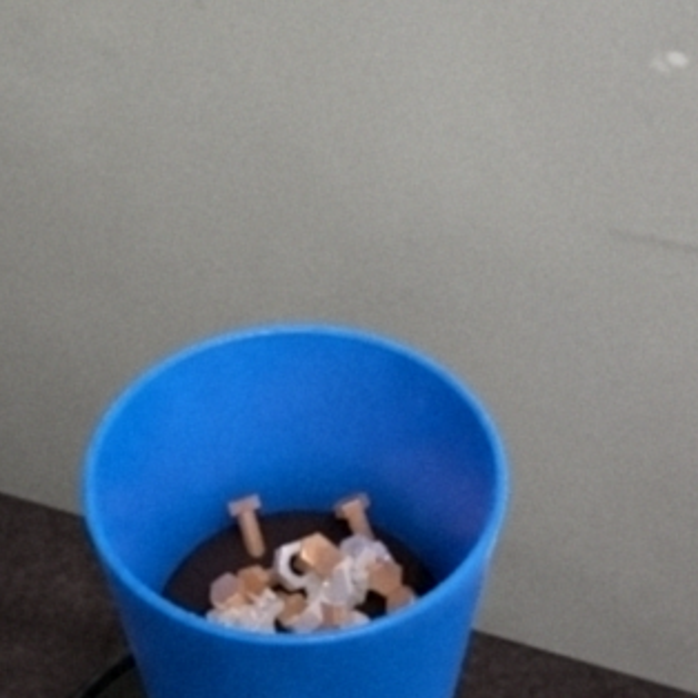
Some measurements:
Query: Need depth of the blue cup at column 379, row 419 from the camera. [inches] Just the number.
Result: 8.6
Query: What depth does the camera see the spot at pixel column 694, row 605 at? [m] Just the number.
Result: 0.746
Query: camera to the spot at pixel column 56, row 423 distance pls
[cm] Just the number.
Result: 83.8
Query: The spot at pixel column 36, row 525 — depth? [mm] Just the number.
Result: 413
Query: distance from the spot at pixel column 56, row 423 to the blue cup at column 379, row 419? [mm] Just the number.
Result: 649
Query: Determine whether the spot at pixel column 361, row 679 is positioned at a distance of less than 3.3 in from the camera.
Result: No
